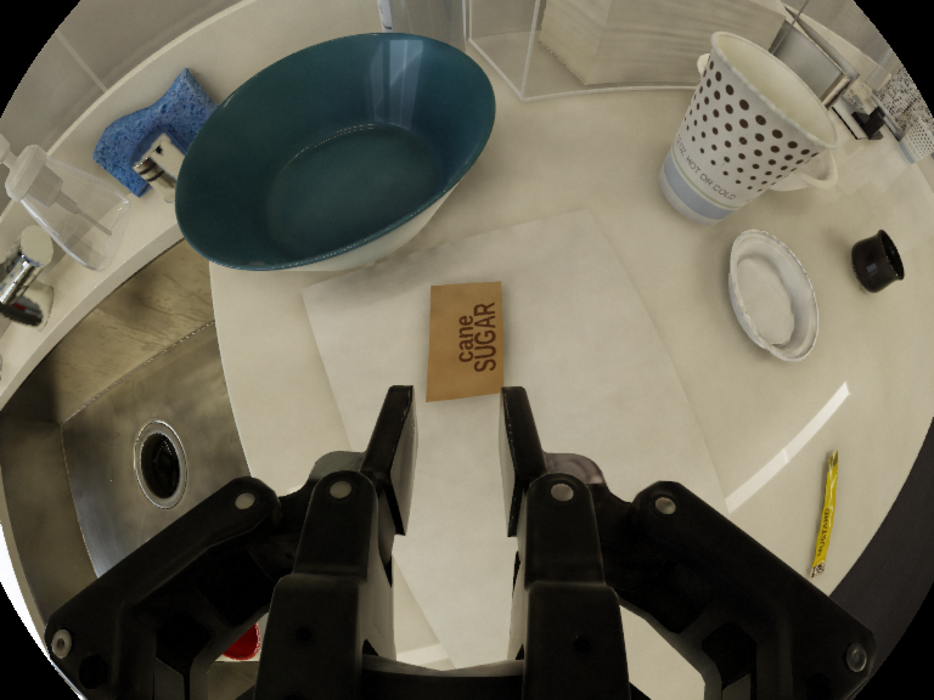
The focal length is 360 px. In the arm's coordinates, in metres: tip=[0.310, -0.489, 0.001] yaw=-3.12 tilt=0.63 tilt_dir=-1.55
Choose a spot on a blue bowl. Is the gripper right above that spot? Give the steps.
Blue bowl: pixel (321, 174)
Going straight down, the gripper lands at: (461, 420)
Error right in the image ≈ -0.094 m
Error up in the image ≈ 0.156 m
Image right, in the arm's axes = (cos(yaw), sin(yaw)) = (cos(-3.12), sin(-3.12)) = (-1.000, -0.022)
Image up, in the arm's axes = (-sin(yaw), cos(yaw)) = (0.022, -1.000)
Move = error right × image right + error up × image up = -0.094 × (-1.000, -0.022) + 0.156 × (0.022, -1.000) = (0.097, -0.154) m
Target = tip + move = (0.310, -0.489) + (0.097, -0.154) = (0.407, -0.643) m
Distance to move = √(0.097² + (-0.154)²) = 0.182 m
Lined up (within 0.02 m)? 0.182 ≥ 0.02, so no
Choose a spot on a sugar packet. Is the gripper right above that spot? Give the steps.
Sugar packet: pixel (457, 339)
Going straight down, the gripper lands at: (461, 420)
Error right in the image ≈ -0.002 m
Error up in the image ≈ 0.039 m
Image right, in the arm's axes = (cos(yaw), sin(yaw)) = (cos(-3.12), sin(-3.12)) = (-1.000, -0.022)
Image up, in the arm's axes = (-sin(yaw), cos(yaw)) = (0.022, -1.000)
Move = error right × image right + error up × image up = -0.002 × (-1.000, -0.022) + 0.039 × (0.022, -1.000) = (0.003, -0.039) m
Target = tip + move = (0.310, -0.489) + (0.003, -0.039) = (0.313, -0.528) m
Distance to move = √(0.003² + (-0.039)²) = 0.039 m
Lined up (within 0.02 m)? 0.039 ≥ 0.02, so no
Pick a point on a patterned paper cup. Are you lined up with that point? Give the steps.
Patterned paper cup: pixel (735, 106)
Going straight down, the gripper lands at: (461, 420)
Error right in the image ≈ 0.132 m
Error up in the image ≈ 0.133 m
Image right, in the arm's axes = (cos(yaw), sin(yaw)) = (cos(-3.12), sin(-3.12)) = (-1.000, -0.022)
Image up, in the arm's axes = (-sin(yaw), cos(yaw)) = (0.022, -1.000)
Move = error right × image right + error up × image up = 0.132 × (-1.000, -0.022) + 0.133 × (0.022, -1.000) = (-0.129, -0.136) m
Target = tip + move = (0.310, -0.489) + (-0.129, -0.136) = (0.181, -0.625) m
Distance to move = √((-0.129)² + (-0.136)²) = 0.187 m
Lined up (within 0.02 m)? 0.187 ≥ 0.02, so no
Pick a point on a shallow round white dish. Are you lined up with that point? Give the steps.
Shallow round white dish: pixel (788, 301)
Going straight down, the gripper lands at: (461, 420)
Error right in the image ≈ 0.240 m
Error up in the image ≈ 0.070 m
Image right, in the arm's axes = (cos(yaw), sin(yaw)) = (cos(-3.12), sin(-3.12)) = (-1.000, -0.022)
Image up, in the arm's axes = (-sin(yaw), cos(yaw)) = (0.022, -1.000)
Move = error right × image right + error up × image up = 0.240 × (-1.000, -0.022) + 0.070 × (0.022, -1.000) = (-0.238, -0.075) m
Target = tip + move = (0.310, -0.489) + (-0.238, -0.075) = (0.072, -0.564) m
Distance to move = √((-0.238)² + (-0.075)²) = 0.250 m
Lined up (within 0.02 m)? 0.250 ≥ 0.02, so no
